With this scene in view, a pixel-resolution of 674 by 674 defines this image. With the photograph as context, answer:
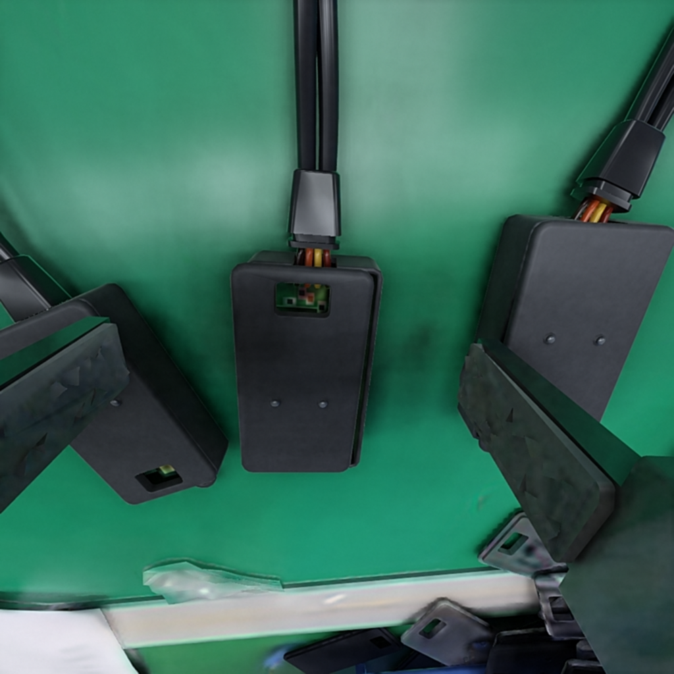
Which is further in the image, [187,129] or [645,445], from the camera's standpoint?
[645,445]

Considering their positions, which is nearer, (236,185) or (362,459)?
(236,185)

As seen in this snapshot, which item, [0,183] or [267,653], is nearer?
[0,183]

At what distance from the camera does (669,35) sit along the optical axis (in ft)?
0.24

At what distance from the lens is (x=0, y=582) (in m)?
0.16

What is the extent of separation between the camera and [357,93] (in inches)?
3.08

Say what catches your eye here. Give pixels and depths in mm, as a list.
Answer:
- clear plastic scrap [195,584]: 154 mm
- black housing cover [325,351]: 88 mm
- electronic component [316,21]: 60 mm

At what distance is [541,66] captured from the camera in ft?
0.25

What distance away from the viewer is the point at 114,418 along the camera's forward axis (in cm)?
9.6

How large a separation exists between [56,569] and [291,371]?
0.17m

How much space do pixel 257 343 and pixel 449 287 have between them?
0.06 meters

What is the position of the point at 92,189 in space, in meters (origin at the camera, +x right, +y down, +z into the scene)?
(-0.064, -0.038, 0.086)

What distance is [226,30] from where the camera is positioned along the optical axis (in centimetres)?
7.3

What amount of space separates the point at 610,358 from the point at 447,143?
72mm

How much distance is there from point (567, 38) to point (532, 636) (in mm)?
238

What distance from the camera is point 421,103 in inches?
3.13

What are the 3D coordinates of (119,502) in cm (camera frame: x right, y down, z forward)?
(-9.0, 6.9, 13.6)

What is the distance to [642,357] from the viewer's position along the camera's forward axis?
0.368ft
